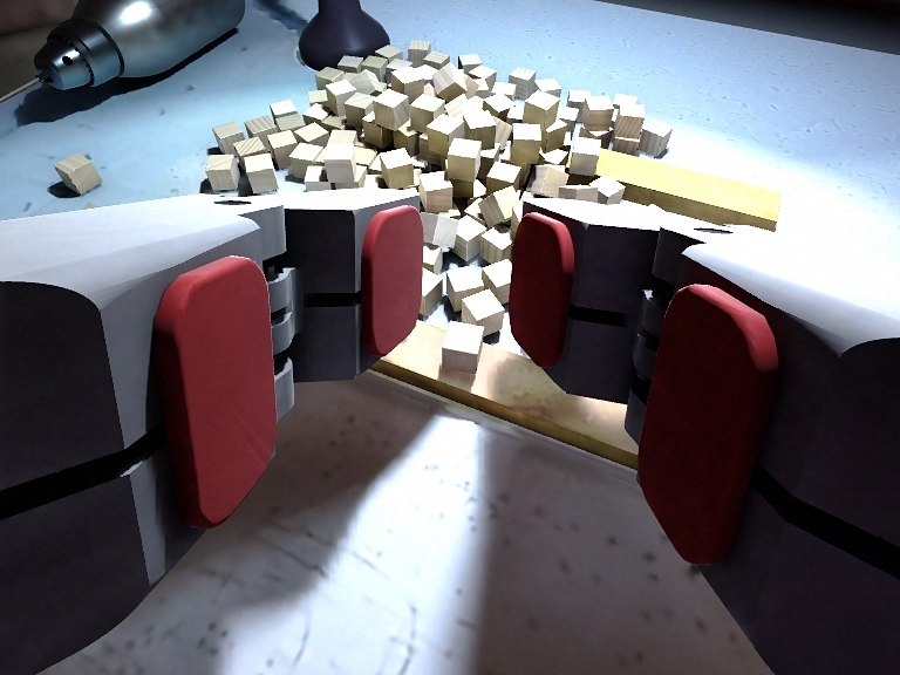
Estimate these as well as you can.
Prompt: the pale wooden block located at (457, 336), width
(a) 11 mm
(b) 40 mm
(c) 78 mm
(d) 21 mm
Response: (a)

